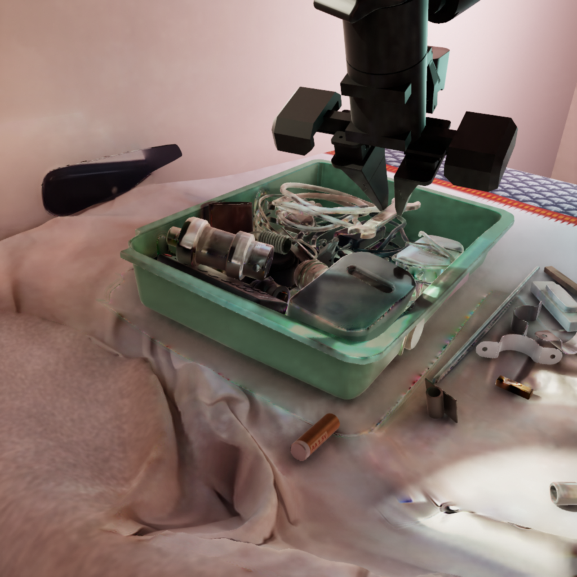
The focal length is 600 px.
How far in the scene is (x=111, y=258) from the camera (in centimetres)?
64.3

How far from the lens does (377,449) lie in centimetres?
44.0

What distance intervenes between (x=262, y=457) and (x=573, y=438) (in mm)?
255

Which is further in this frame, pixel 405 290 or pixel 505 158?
pixel 405 290

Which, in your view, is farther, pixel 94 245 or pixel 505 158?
pixel 94 245

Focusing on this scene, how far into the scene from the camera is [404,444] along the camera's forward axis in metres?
0.448

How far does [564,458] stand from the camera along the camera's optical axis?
44.6 centimetres

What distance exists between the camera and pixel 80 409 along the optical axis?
1.457 feet

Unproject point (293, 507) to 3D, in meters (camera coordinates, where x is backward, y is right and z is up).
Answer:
(-0.371, 0.003, -0.136)

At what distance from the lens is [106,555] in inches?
11.14

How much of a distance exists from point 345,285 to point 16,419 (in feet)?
0.873

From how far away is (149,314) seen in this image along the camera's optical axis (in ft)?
1.950

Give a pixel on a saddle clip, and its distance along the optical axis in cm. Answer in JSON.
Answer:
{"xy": [513, 345], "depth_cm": 57.1}

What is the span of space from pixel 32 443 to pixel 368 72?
0.338m

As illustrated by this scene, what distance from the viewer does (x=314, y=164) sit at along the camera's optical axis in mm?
813

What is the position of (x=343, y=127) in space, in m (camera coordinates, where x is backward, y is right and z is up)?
(-0.486, 0.045, 0.131)

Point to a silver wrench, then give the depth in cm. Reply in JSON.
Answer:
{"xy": [386, 214], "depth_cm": 52.6}

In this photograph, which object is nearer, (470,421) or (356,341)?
(356,341)

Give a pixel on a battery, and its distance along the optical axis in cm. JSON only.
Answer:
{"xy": [310, 444], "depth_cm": 41.6}

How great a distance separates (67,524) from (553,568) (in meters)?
0.276
